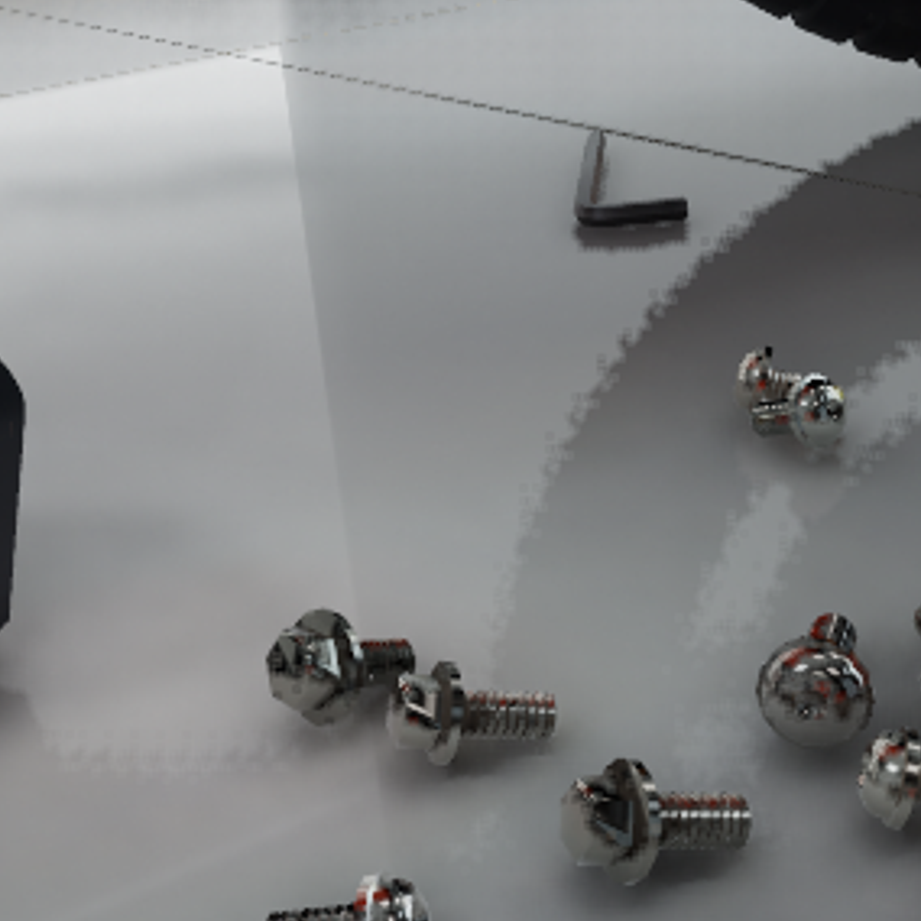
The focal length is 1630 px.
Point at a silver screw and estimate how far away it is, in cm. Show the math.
Location: (416, 708)
Opposite edges: (386, 726), (531, 693)
Size in pixels = √((531 - 386)² + (726 - 693)²) = 149 px
Actual size ≈ 1.7 cm
Depth = focal length · actual size / size in pixels = 1630 · 1.7 / 149 = 18.6 cm
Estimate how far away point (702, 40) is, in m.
0.61
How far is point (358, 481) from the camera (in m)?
0.26
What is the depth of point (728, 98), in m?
0.51
